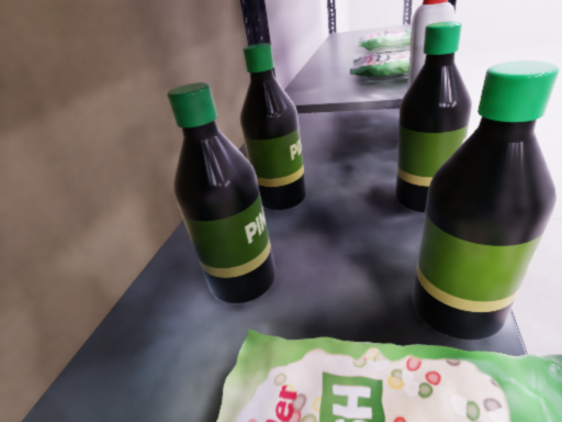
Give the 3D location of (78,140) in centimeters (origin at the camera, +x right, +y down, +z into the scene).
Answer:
(-19.1, -6.7, 31.5)

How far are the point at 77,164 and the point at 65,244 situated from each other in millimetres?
75

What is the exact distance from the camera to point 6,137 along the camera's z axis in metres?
0.254

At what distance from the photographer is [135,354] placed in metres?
0.300

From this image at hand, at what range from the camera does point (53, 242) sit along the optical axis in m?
0.293

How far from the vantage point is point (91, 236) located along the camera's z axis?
332 mm

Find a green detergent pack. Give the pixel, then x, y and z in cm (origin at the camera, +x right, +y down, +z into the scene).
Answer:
(392, 60), at (29.2, -39.3, 87.5)

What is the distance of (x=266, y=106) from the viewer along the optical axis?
380 millimetres

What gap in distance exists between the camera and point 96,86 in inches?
13.07

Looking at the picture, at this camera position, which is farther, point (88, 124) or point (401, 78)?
point (401, 78)

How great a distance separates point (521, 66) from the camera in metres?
0.176

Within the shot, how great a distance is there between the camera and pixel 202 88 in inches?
9.38

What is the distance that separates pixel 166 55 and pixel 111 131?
15.0 centimetres

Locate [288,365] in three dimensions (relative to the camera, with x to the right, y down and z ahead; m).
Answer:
(0.005, 0.105, 0.227)

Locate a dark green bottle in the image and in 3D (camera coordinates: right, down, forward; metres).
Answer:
(281, 188), at (0.001, -0.029, 0.431)

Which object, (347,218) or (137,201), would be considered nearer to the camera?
(137,201)

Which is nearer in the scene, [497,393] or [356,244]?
[497,393]

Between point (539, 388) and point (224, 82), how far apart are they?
1.911 ft

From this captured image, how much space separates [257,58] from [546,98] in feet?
0.892
